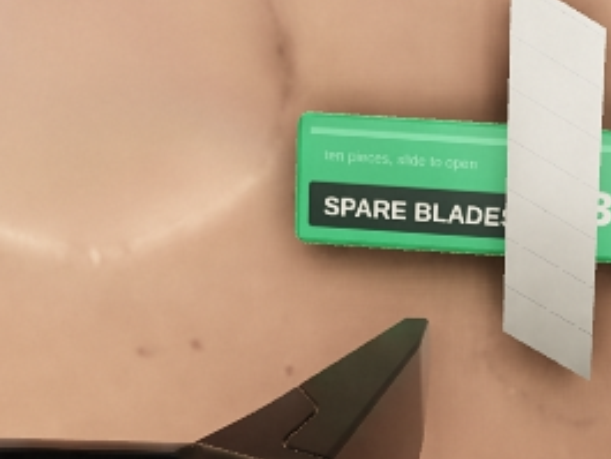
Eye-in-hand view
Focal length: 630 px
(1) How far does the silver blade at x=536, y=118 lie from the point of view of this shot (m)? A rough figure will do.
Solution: 0.12
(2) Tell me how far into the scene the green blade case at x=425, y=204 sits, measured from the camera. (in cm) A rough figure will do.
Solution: 13
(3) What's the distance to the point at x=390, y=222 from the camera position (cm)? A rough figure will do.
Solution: 13
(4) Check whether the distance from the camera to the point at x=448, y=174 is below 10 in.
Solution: Yes.
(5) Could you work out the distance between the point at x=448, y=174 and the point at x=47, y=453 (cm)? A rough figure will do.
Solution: 10
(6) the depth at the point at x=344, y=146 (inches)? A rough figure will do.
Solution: 5
